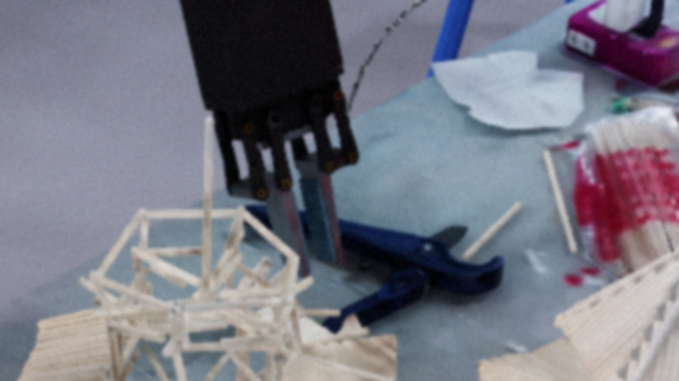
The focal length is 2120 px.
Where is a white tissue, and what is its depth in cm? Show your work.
Pixel: (517, 84)
Edges: (445, 90), (581, 90)
Size in pixels = 581 - 445 = 136 px
True size ≈ 11.5 cm
Depth = focal length · true size / size in pixels = 2120 · 11.5 / 136 = 179.3 cm
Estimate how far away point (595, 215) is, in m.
1.61
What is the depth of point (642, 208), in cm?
160.9
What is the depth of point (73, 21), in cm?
330.7
